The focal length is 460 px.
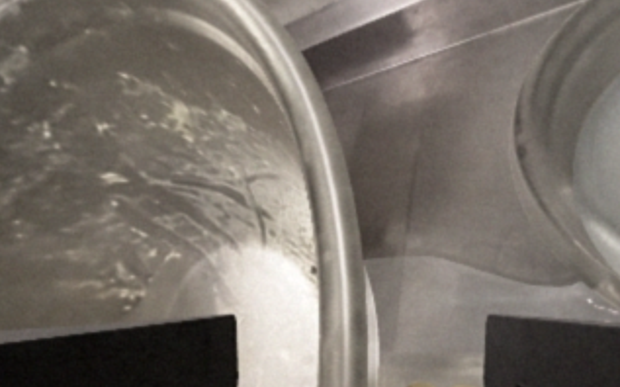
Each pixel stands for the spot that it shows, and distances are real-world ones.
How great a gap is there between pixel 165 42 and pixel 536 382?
0.544 feet

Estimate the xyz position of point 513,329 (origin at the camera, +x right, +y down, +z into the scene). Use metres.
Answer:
(0.031, 0.021, 0.068)

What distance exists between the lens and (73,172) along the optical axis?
0.811 ft

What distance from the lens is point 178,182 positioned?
26.2cm

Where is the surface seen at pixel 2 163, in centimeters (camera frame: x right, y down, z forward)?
(-14.6, -1.5, 23.4)

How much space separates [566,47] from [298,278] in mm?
207

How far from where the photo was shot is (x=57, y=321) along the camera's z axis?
10.42 inches

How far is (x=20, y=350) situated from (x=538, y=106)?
27.1 cm

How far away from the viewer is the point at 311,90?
0.315 ft

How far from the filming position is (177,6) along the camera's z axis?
151 mm

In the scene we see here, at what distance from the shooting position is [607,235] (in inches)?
8.92

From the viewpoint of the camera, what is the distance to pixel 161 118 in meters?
0.225

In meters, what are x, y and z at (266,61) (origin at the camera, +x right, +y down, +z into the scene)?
(-0.009, -0.030, 0.107)

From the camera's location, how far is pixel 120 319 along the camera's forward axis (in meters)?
0.278

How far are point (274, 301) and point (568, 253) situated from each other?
0.465ft

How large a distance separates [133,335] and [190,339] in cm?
1.5

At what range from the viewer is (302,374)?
22.2 cm
